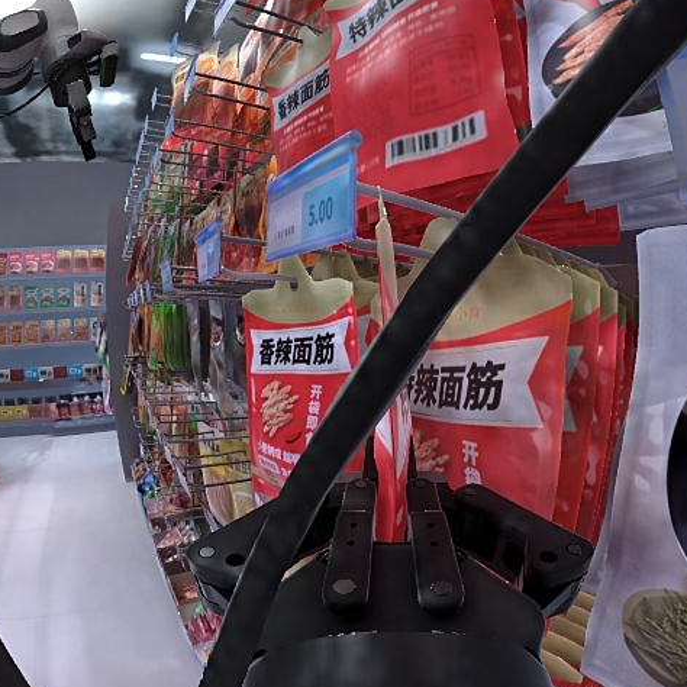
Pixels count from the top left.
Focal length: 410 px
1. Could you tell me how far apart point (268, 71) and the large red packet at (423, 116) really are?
560 mm.
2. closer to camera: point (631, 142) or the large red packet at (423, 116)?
Point (631, 142).
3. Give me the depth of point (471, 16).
190 mm.
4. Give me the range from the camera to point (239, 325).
958 mm.
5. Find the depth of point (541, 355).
169 mm.
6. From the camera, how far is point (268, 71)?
627 mm.
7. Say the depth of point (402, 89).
240 mm.
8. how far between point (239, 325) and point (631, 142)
899 mm.
